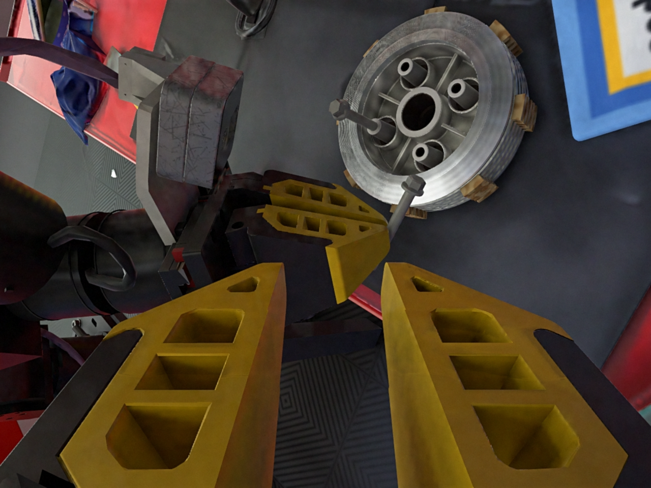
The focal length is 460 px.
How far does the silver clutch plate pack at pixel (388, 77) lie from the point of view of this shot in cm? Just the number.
28.2
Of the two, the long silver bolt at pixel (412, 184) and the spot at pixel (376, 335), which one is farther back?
spot at pixel (376, 335)
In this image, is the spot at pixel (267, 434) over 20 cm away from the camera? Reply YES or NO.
NO
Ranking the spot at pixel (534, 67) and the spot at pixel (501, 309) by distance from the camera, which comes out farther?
spot at pixel (534, 67)
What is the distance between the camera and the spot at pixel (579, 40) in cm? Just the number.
22.9
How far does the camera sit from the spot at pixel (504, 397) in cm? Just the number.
6.2
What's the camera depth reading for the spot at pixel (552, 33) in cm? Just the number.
24.3
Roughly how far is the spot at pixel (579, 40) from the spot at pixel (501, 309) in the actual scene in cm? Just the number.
20.9
